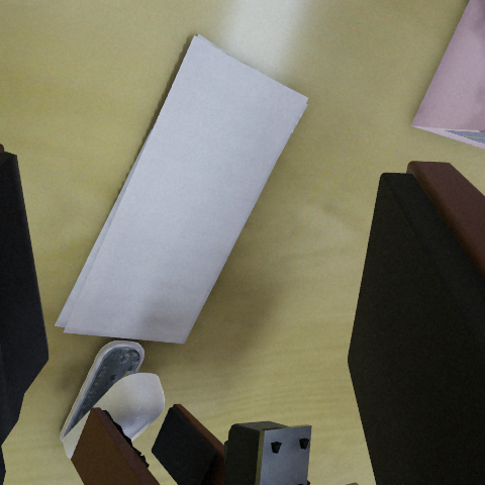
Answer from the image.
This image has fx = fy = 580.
Q: Could you tell me how long the white paper slip located at (186, 250) is in the real world? Give it in inches.
A: 5.4 inches.
Q: How far is the white paper slip located at (186, 250) from me, looking through this camera? Give it in inches.
A: 10.7 inches.
